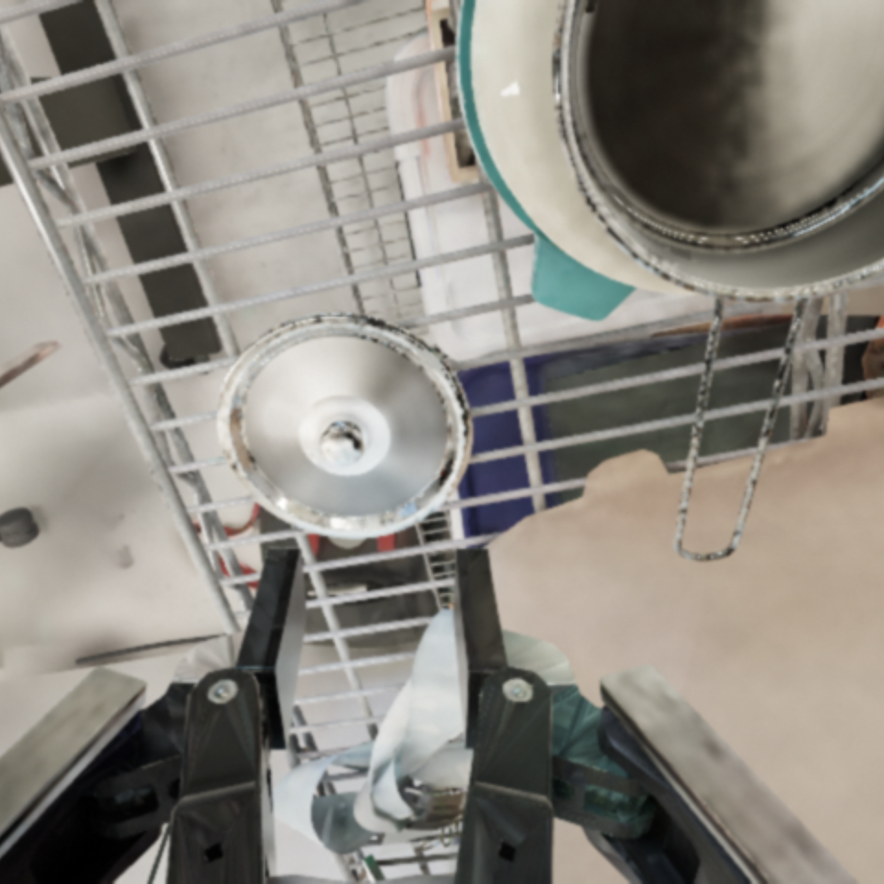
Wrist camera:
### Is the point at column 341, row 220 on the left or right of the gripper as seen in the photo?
Left

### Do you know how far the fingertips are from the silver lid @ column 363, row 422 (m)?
Roughly 0.107 metres

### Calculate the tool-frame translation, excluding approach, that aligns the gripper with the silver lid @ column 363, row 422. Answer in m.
0.009 metres left, 0.011 metres down

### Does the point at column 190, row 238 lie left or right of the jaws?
Left

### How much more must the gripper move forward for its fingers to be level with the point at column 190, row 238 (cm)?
Roughly 11.6 centimetres

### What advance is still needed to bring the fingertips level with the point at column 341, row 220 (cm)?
Roughly 11.1 centimetres

